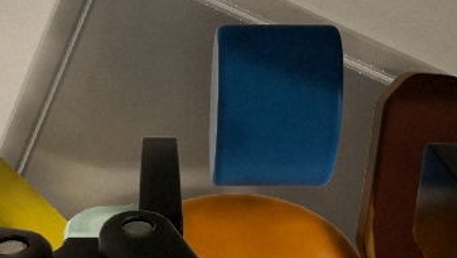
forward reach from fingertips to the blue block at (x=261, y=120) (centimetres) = 2.2
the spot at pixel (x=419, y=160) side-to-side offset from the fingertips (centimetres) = right by 3.8
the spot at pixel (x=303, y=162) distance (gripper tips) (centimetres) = 2.4
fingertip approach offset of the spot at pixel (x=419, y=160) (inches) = 1.3
